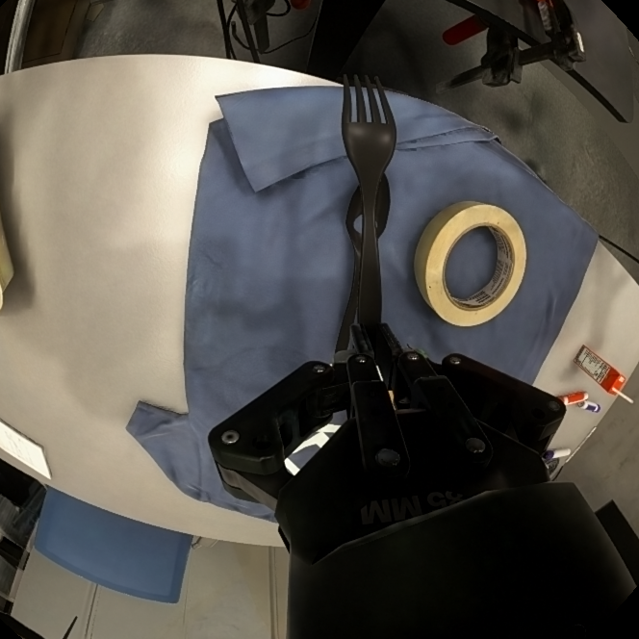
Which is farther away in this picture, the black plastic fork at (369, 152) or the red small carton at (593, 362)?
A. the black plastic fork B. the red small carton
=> B
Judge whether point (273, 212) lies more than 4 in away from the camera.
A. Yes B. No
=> A
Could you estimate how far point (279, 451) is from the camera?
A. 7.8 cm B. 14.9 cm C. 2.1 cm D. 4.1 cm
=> A
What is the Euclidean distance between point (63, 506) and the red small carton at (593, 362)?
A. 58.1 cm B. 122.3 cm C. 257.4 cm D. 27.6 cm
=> B
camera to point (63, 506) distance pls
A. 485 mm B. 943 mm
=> A
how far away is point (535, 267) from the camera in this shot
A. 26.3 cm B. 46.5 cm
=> A
